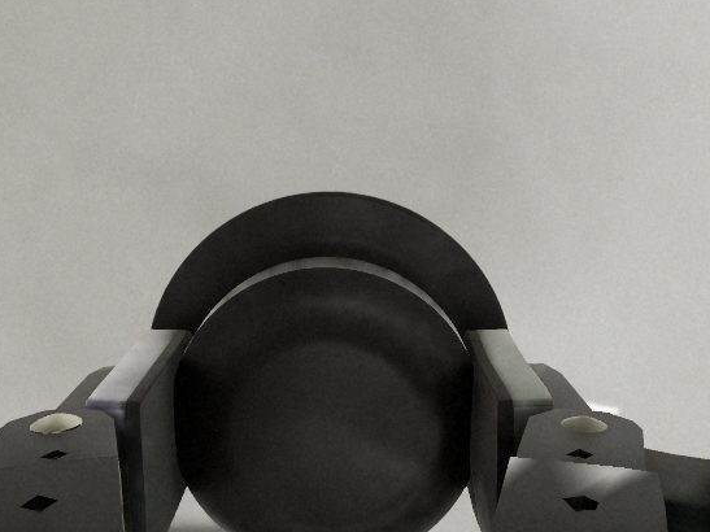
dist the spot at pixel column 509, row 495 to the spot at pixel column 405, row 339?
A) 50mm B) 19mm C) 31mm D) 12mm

A

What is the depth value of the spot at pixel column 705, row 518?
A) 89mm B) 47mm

A

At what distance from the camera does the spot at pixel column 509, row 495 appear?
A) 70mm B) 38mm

A

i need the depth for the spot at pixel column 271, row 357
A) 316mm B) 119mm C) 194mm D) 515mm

B

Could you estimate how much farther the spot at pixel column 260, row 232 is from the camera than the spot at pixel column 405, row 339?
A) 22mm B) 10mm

A

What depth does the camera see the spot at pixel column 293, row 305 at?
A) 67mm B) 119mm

B

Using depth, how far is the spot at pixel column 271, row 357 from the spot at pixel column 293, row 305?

8mm

